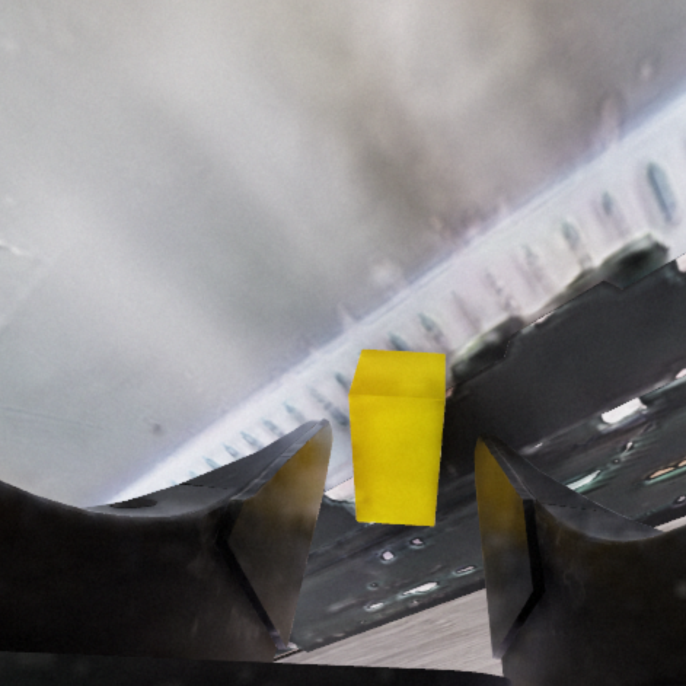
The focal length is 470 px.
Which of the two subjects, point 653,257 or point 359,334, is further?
point 359,334

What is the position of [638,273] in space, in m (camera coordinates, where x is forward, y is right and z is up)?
(0.118, 0.079, 0.018)

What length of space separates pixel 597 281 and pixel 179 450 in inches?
5.92

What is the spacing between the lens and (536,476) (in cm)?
9.5

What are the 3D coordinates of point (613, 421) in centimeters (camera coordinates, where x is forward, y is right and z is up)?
(14.1, 9.0, -2.6)

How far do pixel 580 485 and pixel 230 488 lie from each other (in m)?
0.131

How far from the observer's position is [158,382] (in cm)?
16.6

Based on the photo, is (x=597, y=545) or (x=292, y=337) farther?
(x=292, y=337)

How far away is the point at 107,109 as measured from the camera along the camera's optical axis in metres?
0.129

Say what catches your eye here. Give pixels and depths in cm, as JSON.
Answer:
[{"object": "yellow block", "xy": [382, 466], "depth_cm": 13.3}]

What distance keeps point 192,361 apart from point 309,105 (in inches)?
3.22

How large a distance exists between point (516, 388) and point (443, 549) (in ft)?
0.292

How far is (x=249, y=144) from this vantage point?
125 mm

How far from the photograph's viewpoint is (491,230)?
122 mm

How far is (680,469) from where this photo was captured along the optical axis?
145 mm

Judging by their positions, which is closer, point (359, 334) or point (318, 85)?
point (318, 85)

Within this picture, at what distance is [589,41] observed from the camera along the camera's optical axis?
101mm

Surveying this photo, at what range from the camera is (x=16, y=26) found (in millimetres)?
125
